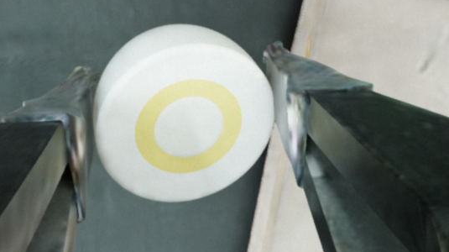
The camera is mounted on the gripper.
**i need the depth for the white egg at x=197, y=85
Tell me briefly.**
About 13.8 cm.

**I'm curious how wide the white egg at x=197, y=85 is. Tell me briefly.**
The white egg at x=197, y=85: about 3.9 cm.

